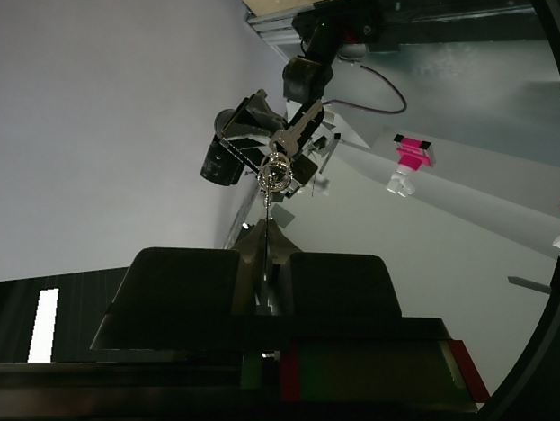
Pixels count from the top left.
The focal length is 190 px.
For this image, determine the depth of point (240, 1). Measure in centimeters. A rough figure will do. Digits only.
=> 52
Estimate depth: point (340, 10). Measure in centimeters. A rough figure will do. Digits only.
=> 35
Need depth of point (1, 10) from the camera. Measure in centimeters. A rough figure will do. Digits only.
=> 33
